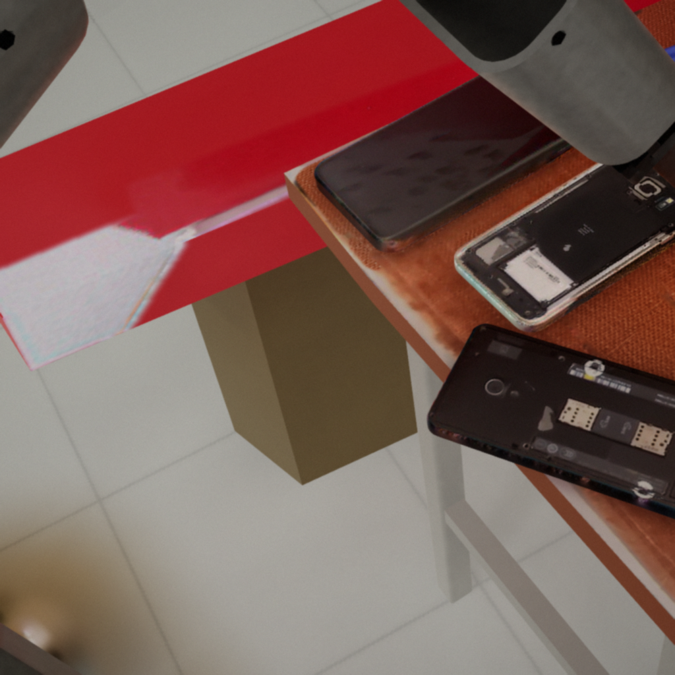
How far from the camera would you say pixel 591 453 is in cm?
59.2

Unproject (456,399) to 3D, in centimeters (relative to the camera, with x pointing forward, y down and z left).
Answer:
(62.2, 3.2, -6.1)

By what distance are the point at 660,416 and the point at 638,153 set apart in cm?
20.5

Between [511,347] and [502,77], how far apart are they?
0.911ft

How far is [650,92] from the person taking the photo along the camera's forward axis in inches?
16.16

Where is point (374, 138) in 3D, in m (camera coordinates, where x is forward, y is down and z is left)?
(0.747, -0.122, -0.023)

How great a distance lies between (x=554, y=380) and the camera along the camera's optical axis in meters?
0.62

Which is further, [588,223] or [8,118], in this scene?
[588,223]

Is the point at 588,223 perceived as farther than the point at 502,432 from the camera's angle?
Yes

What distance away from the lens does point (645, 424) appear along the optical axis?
599 mm

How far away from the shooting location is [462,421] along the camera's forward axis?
61.3cm

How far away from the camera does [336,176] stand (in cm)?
73.0

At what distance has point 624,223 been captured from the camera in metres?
0.68

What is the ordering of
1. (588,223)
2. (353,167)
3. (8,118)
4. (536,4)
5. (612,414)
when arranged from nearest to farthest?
(8,118) < (536,4) < (612,414) < (588,223) < (353,167)

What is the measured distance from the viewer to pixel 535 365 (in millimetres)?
629

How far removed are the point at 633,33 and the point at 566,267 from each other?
0.28m

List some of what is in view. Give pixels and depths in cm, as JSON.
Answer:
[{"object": "black phone", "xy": [616, 432], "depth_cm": 59.8}, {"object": "dark glossy touchscreen", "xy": [454, 159], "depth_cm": 72.7}]

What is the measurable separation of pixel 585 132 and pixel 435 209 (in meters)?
0.29
